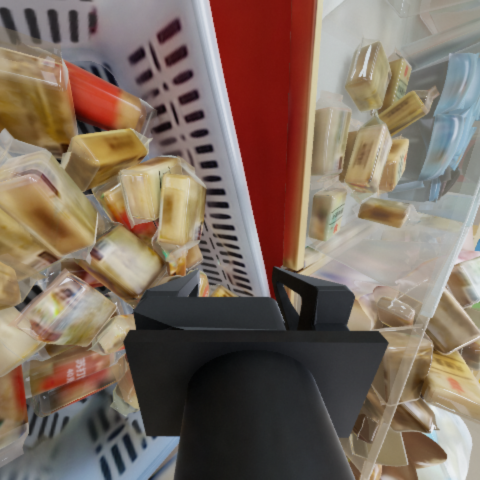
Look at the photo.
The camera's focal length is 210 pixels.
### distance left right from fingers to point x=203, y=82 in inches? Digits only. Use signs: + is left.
1.1

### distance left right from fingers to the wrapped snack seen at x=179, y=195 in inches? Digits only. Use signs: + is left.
2.1

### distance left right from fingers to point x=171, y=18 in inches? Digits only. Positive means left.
2.0

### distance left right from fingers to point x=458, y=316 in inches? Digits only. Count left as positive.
-10.3

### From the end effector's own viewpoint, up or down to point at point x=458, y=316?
down

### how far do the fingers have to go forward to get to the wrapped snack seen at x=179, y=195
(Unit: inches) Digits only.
1.4

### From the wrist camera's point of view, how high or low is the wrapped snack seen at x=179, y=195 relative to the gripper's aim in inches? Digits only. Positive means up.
2.5

